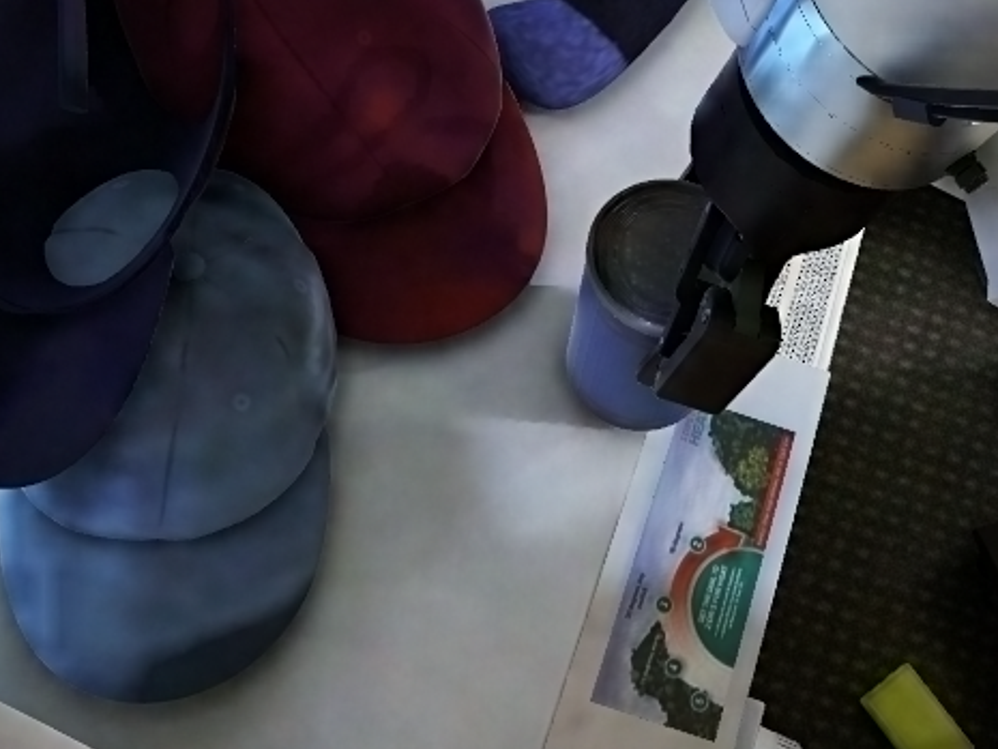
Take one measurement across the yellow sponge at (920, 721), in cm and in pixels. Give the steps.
Real span ≈ 6.9 cm
Endpoints: (892, 744), (941, 706)
Apparent span = sqrt((941 - 892)^2 + (744 - 706)^2) = 62 px
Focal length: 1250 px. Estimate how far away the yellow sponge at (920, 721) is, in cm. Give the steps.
Distance from the camera = focal length * real span / apparent span = 1250 * 6.9 / 62 = 139.1 cm
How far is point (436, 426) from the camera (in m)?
0.599
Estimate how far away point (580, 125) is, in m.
0.685
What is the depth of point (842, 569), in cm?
142.2
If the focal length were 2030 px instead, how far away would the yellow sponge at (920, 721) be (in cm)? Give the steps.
Distance from the camera = focal length * real span / apparent span = 2030 * 6.9 / 62 = 225.9 cm
